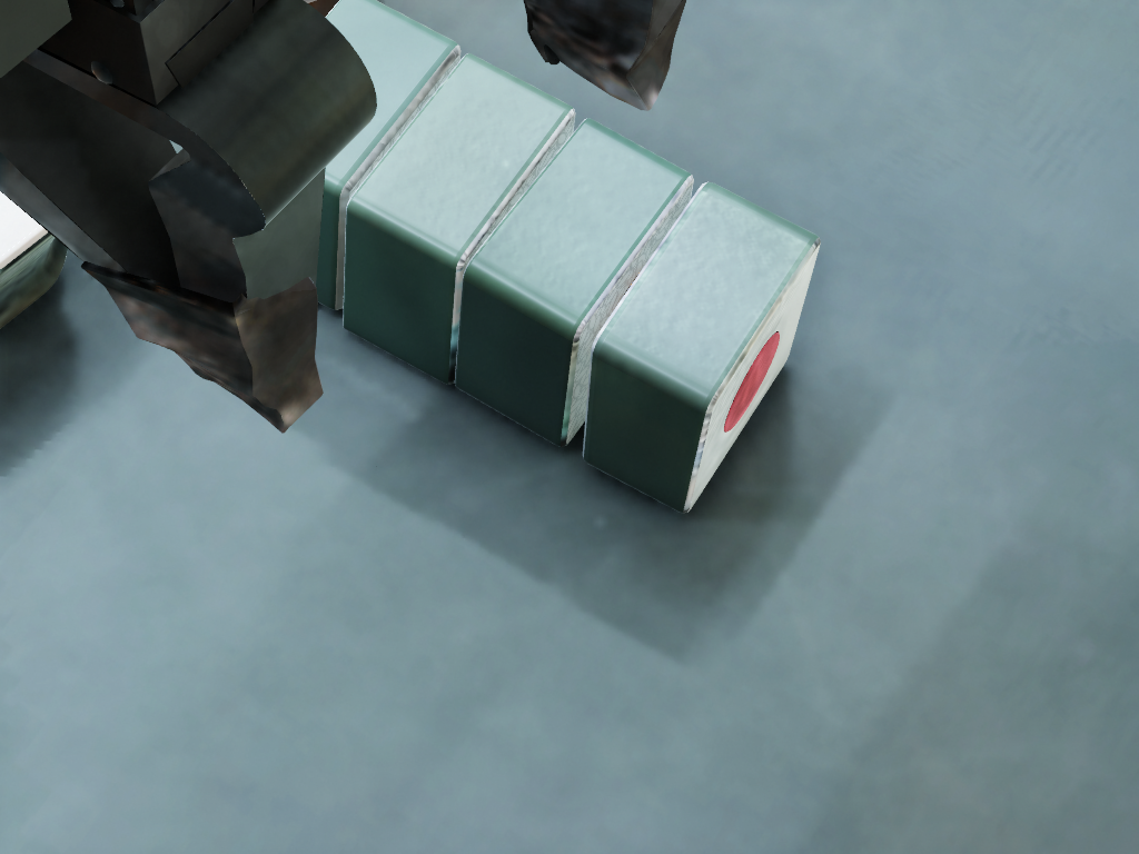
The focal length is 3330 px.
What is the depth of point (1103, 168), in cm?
58.8
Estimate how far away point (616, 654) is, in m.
0.533
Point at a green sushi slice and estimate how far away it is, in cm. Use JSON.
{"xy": [728, 348], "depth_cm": 51.8}
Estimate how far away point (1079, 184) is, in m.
0.586
